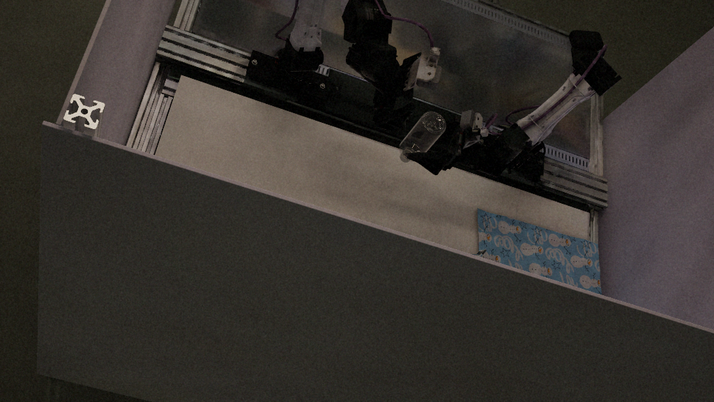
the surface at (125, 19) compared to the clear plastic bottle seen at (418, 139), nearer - the surface at (125, 19)
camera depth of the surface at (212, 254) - 95 centimetres
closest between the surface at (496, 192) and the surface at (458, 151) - the surface at (458, 151)
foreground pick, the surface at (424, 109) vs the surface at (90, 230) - the surface at (90, 230)
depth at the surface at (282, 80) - 195 centimetres
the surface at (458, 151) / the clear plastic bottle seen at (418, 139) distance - 9 centimetres
